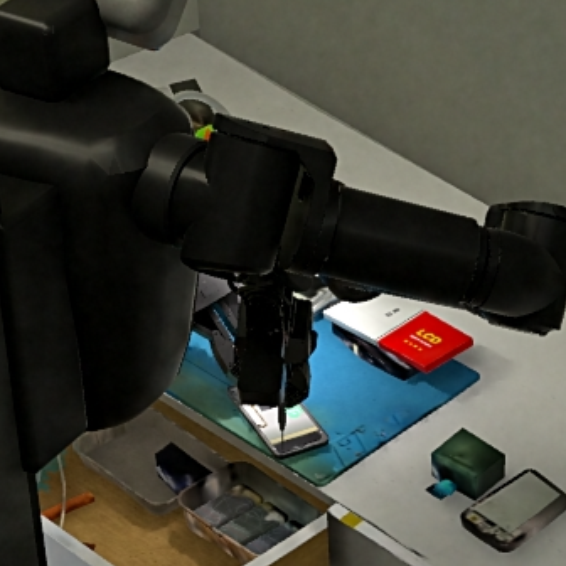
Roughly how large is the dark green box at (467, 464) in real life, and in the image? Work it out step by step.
Actual size ≈ 7.7 cm
Edge pixels: (438, 446), (496, 483)
Apparent size = sqrt((496 - 438)^2 + (483 - 446)^2) = 69 px
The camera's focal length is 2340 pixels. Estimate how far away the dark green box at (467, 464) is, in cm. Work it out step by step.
Depth = focal length * actual size / apparent size = 2340 * 7.7 / 69 = 261.1 cm
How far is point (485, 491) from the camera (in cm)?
262.6
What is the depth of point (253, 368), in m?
2.434
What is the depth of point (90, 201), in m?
2.126
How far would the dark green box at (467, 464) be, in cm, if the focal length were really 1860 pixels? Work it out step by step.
Depth = focal length * actual size / apparent size = 1860 * 7.7 / 69 = 207.6 cm
